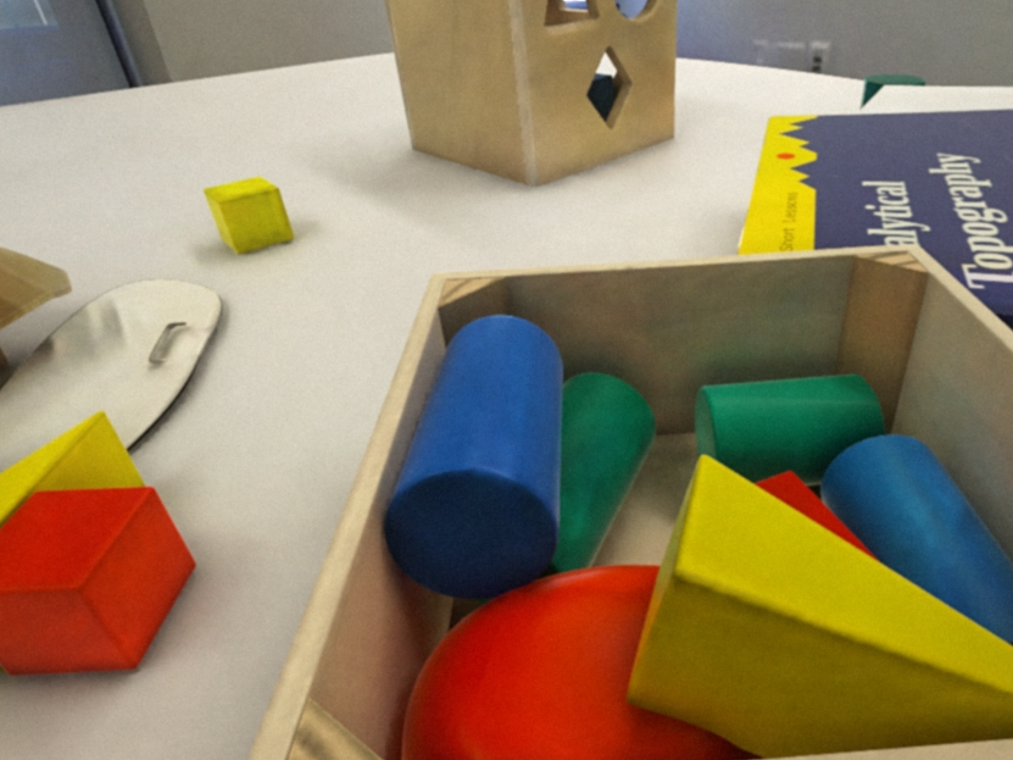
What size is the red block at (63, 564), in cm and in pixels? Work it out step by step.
Actual span ≈ 4.2 cm
Edges: (12, 516), (149, 645)
Apparent span = √((149 − 12)² + (645 − 516)²) = 188 px
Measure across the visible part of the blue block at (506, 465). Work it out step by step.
Actual span ≈ 2.8 cm
Edges: (415, 432), (559, 485)
Apparent span = √((559 − 415)² + (485 − 432)²) = 153 px
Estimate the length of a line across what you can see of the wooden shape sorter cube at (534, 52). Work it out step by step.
Actual span ≈ 19.3 cm
Edges: (395, 57), (676, 47)
Apparent span = √((676 − 395)² + (57 − 47)²) = 281 px
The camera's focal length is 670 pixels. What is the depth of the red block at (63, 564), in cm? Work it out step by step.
Depth = focal length × actual span ÷ apparent span = 670 × 4.2 ÷ 188 = 15.0 cm
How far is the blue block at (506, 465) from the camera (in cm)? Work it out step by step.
Depth = focal length × actual span ÷ apparent span = 670 × 2.8 ÷ 153 = 12.3 cm
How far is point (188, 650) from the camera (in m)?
0.154
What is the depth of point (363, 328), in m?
0.277
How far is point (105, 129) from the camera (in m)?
0.591
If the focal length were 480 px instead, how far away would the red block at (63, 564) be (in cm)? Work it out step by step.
Depth = focal length × actual span ÷ apparent span = 480 × 4.2 ÷ 188 = 10.7 cm
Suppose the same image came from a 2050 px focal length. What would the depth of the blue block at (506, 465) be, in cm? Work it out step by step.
Depth = focal length × actual span ÷ apparent span = 2050 × 2.8 ÷ 153 = 37.5 cm
